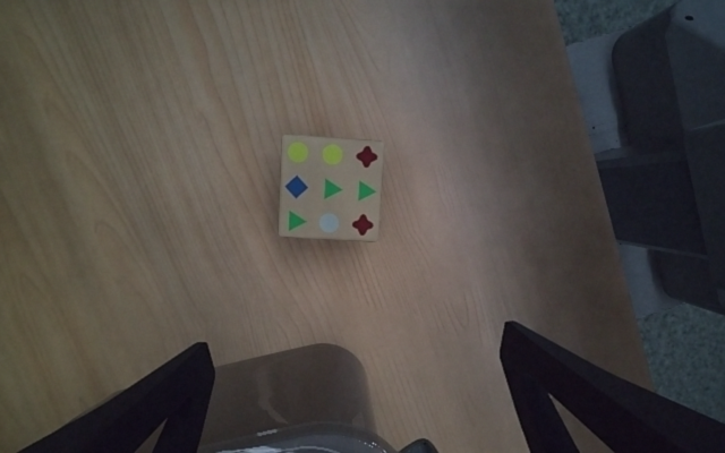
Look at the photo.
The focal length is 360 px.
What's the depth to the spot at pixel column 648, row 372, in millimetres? Around 275 mm
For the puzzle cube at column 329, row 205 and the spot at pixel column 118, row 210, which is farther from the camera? The spot at pixel column 118, row 210
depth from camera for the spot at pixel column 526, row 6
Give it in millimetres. Around 247 mm
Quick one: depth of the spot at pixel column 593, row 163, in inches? Around 10 in
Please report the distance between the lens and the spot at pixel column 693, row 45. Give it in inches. Around 19 in
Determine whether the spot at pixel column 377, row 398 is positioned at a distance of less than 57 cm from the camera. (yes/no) Yes
